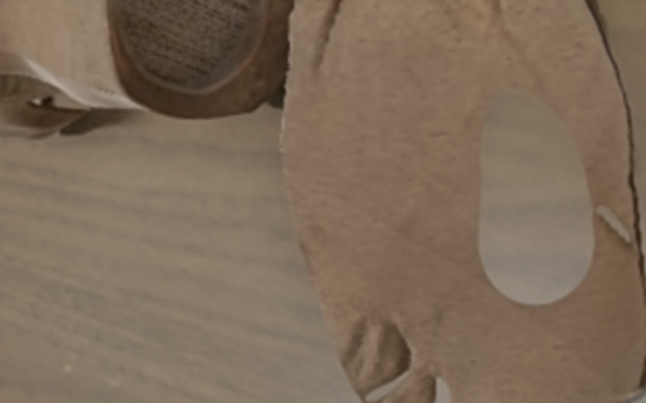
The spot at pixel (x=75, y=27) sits 19.6 cm from the camera.
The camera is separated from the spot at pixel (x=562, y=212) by 18.6 cm.
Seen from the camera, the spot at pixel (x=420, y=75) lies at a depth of 20.2 cm.
